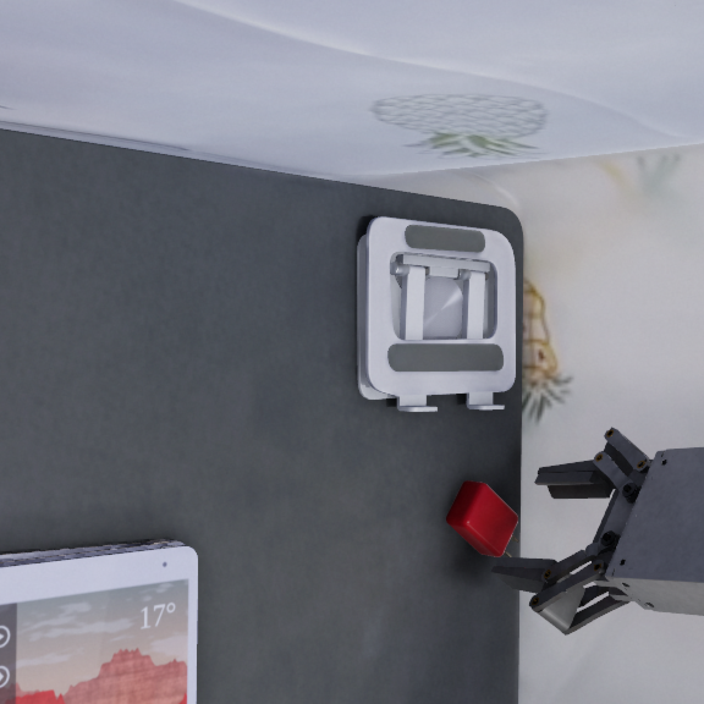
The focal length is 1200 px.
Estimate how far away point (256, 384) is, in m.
0.727
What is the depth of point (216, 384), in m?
0.707
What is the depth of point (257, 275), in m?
0.727
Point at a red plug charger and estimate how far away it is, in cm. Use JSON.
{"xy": [477, 507], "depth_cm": 82.7}
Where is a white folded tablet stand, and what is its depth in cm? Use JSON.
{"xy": [405, 344], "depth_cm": 78.8}
